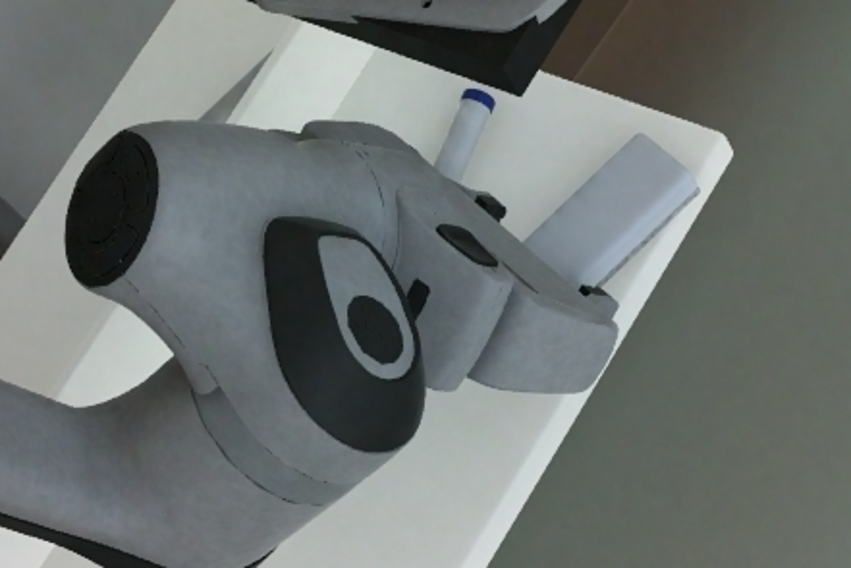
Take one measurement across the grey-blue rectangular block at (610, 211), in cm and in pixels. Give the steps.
Real size ~ 4.6 cm
Opposite edges: (584, 183), (644, 246)
Size in pixels = sqrt((644 - 584)**2 + (246 - 183)**2) = 87 px
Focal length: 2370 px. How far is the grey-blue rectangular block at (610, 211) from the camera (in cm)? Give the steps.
Distance = focal length * real size / size in pixels = 2370 * 4.6 / 87 = 125.3 cm
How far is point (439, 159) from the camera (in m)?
1.294
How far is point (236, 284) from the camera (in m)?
0.999
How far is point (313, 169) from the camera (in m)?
1.061
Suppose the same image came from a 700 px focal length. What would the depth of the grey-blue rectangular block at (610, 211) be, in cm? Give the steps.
Distance = focal length * real size / size in pixels = 700 * 4.6 / 87 = 37.0 cm
